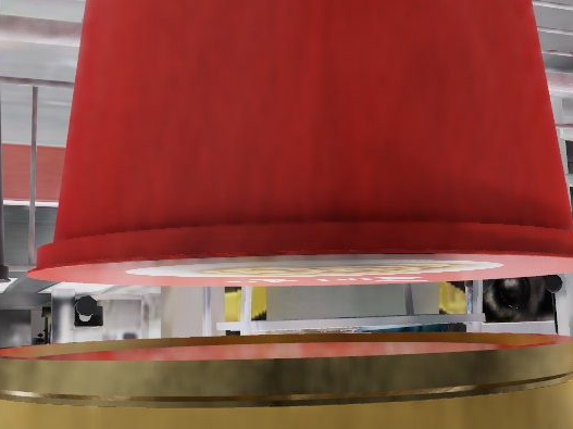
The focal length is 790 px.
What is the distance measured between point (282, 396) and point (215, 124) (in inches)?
2.30

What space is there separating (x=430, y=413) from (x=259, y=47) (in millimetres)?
66

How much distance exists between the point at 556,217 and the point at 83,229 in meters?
0.077

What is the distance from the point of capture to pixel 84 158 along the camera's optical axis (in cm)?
13.2

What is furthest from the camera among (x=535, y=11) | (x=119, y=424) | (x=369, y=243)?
(x=535, y=11)

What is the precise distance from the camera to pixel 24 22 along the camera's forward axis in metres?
0.317

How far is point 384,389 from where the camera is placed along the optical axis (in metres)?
0.067

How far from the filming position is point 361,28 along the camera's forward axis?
0.117m

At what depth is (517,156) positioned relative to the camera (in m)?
0.124

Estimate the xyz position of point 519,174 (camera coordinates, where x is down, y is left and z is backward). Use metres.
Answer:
(-0.006, -0.036, -0.123)

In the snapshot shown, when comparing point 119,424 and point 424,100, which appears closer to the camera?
point 119,424

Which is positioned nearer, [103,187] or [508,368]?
[508,368]

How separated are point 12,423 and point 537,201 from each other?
0.086 m

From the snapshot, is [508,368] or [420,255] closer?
[508,368]

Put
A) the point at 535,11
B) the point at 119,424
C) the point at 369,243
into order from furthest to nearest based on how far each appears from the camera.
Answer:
1. the point at 535,11
2. the point at 369,243
3. the point at 119,424

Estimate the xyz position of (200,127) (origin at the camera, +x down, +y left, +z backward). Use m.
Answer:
(-0.013, 0.013, -0.117)

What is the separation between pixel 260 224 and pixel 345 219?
0.012 meters

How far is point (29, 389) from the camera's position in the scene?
2.87 inches

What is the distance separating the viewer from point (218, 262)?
4.58 inches

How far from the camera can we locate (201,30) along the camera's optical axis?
120 mm

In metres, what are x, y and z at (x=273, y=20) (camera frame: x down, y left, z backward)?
(-0.029, 0.002, -0.118)

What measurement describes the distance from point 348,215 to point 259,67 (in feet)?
0.085

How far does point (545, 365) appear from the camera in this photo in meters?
0.077
